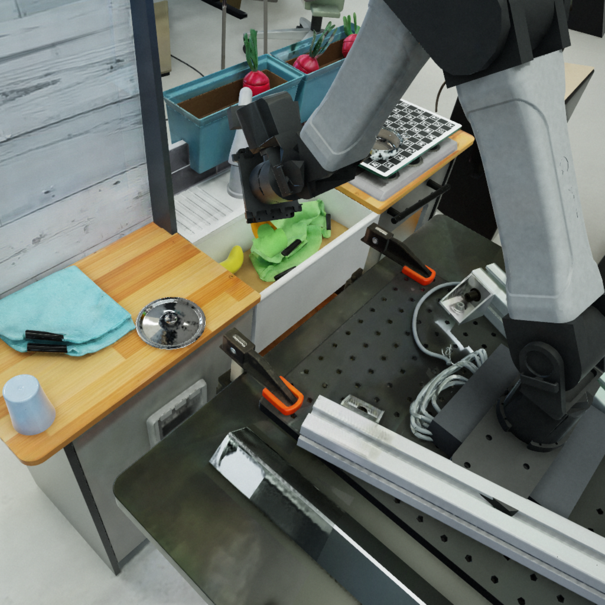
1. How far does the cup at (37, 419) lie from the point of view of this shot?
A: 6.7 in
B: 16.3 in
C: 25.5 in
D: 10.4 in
C
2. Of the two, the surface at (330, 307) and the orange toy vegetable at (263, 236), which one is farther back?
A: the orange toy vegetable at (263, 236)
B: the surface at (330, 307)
A
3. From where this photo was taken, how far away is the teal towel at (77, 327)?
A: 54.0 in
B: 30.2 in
B
